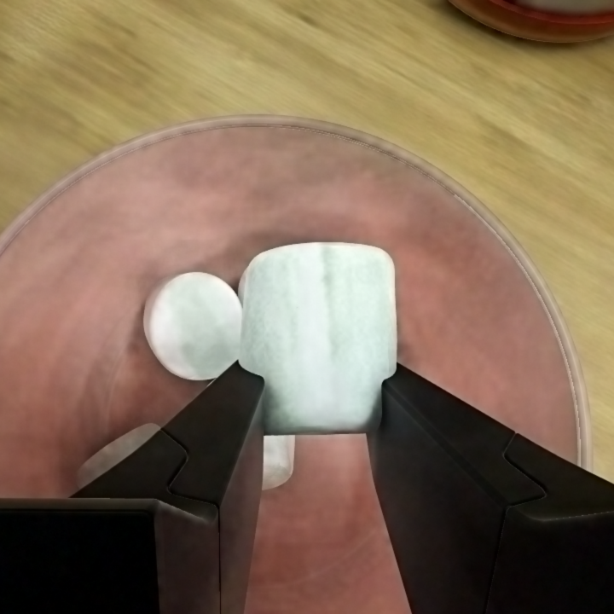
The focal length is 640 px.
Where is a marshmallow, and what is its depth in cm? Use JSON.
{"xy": [325, 326], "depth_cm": 9.6}
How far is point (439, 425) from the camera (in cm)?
8.0
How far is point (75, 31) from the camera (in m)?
0.231
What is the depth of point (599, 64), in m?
0.230
